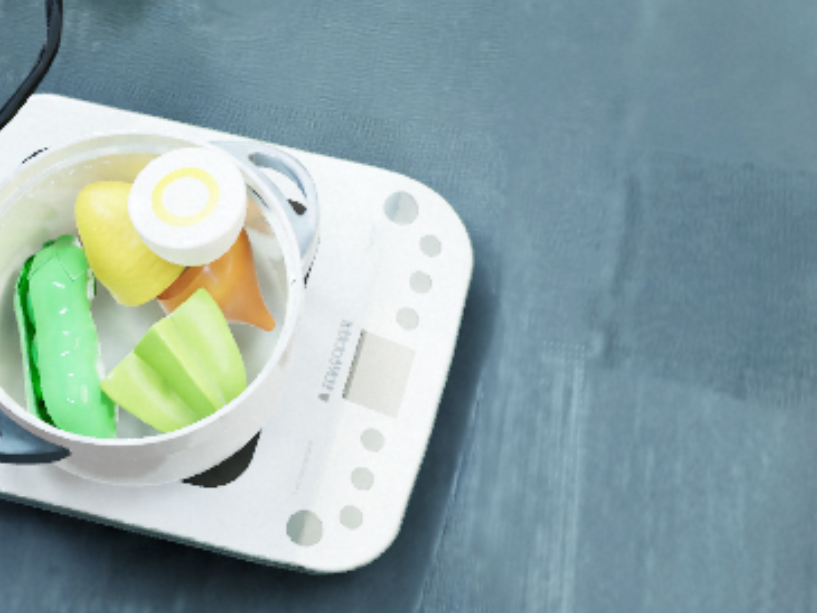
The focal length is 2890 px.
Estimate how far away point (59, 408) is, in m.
0.964
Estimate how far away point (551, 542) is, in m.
1.007
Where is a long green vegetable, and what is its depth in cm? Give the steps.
Location: (70, 285)
Edge pixels: (38, 346), (98, 336)
Apparent size = √((98 − 38)² + (346 − 336)²) = 61 px
Actual size ≈ 2.1 cm
Distance from the camera = focal length × actual size ÷ apparent size = 2890 × 2.1 ÷ 61 = 99.5 cm
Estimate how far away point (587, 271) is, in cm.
104.6
